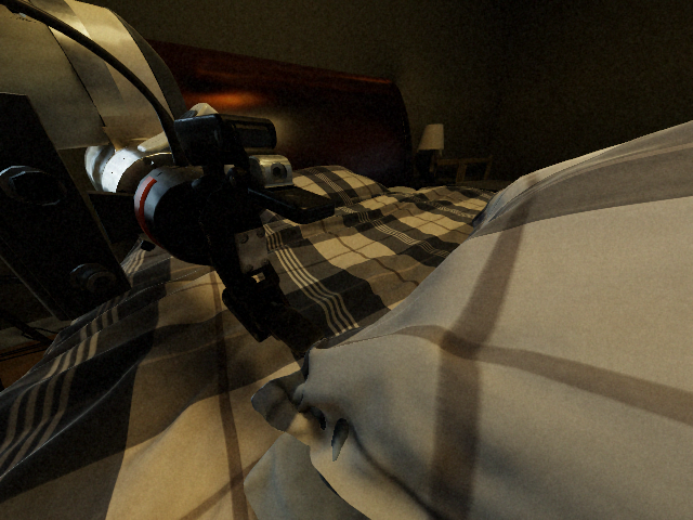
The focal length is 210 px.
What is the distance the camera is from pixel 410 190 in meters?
1.448

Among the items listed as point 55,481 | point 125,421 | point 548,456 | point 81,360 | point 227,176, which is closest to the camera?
point 548,456

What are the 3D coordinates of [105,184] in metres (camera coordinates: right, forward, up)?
(-0.197, 0.172, 0.062)

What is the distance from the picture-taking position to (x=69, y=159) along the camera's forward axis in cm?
97.6

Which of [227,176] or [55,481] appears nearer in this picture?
[227,176]

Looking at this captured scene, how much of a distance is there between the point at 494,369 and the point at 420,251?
1.567 feet

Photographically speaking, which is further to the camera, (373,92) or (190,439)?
(373,92)

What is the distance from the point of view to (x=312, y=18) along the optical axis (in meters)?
1.314

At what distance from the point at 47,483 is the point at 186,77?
1.393 m

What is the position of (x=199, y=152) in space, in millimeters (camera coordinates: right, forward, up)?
(-81, 116, 59)

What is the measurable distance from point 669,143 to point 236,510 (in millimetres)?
342

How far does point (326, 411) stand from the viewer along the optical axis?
0.081 m

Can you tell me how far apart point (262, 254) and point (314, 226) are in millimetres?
496

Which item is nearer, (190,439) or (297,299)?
(190,439)

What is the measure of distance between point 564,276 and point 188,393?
0.298m

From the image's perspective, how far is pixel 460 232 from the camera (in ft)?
2.012

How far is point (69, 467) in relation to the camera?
0.503 feet

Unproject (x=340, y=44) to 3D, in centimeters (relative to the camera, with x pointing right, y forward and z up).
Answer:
(-4.1, 143.8, 146.8)

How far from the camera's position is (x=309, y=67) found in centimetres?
130.8

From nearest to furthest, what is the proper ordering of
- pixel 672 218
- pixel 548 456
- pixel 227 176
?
pixel 548 456 → pixel 672 218 → pixel 227 176

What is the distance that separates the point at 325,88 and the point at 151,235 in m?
1.514

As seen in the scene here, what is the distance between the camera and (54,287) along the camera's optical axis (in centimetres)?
13.5

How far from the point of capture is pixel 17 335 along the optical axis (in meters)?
1.071
